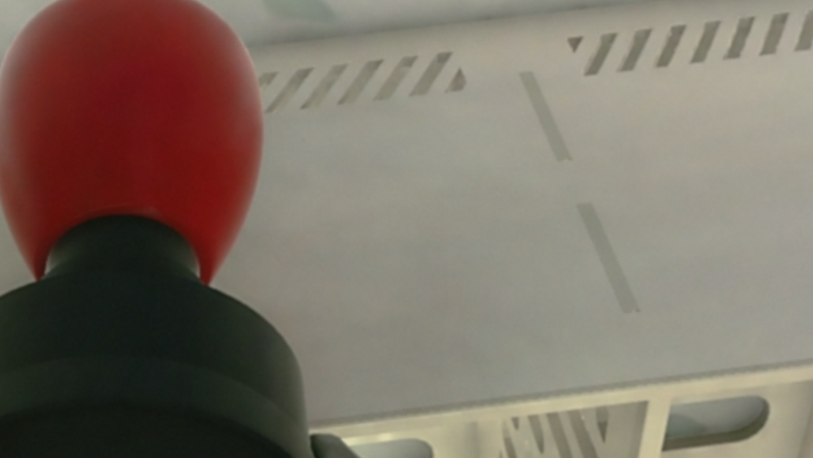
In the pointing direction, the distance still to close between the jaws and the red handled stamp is 3.5 centimetres.
